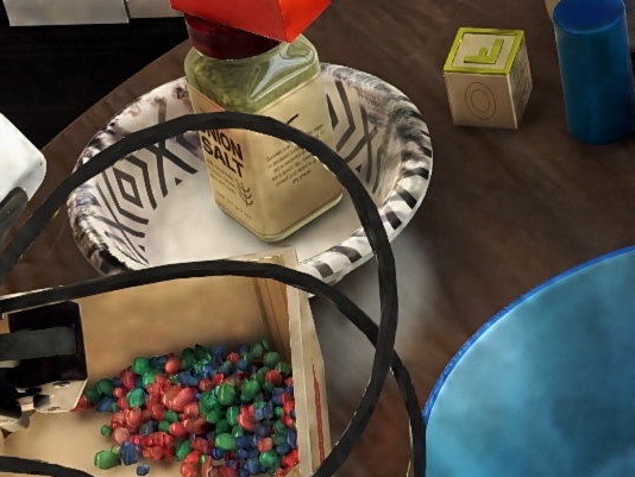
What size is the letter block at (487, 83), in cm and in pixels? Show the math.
Real size ≈ 4.2 cm
Opposite edges: (485, 127), (490, 28)
Apparent size = √((490 - 485)² + (127 - 28)²) = 99 px
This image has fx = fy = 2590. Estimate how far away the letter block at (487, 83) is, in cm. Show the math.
Depth = focal length × real size / apparent size = 2590 × 4.2 / 99 = 109.9 cm
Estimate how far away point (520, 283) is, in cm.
103.0
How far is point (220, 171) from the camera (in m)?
1.067
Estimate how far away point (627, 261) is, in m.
0.903
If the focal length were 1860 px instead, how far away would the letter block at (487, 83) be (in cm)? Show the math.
Depth = focal length × real size / apparent size = 1860 × 4.2 / 99 = 78.9 cm
